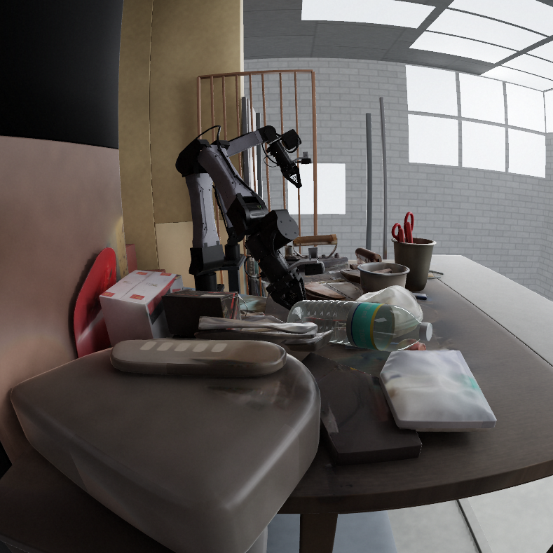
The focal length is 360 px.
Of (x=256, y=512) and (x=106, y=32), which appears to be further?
(x=106, y=32)

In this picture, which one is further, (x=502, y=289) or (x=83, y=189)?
(x=502, y=289)

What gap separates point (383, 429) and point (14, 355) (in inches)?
19.69

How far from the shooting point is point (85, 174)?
0.58 m

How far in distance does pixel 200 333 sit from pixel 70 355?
239 millimetres

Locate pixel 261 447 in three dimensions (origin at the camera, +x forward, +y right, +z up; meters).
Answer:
(0.291, -0.014, -0.152)

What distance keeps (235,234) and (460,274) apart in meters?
0.88

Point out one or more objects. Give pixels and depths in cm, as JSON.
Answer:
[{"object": "white rectangular package", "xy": [414, 396], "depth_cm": 42.6}, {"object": "clear plastic water bottle", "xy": [400, 322], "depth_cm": 53.8}, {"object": "grey plastic casing", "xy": [106, 427], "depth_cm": 30.3}]

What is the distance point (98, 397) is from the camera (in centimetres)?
35.0

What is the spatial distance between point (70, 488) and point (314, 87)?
7.396 ft

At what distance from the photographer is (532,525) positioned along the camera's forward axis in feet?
4.16

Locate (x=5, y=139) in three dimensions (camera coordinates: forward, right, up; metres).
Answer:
(0.360, -0.364, 0.190)

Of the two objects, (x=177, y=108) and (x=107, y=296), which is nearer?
(x=107, y=296)

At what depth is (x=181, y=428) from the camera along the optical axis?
30.6 centimetres

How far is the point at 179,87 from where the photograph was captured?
6.777ft

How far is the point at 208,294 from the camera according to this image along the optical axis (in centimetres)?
62.3

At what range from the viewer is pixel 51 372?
0.41m

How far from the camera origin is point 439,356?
1.736 ft
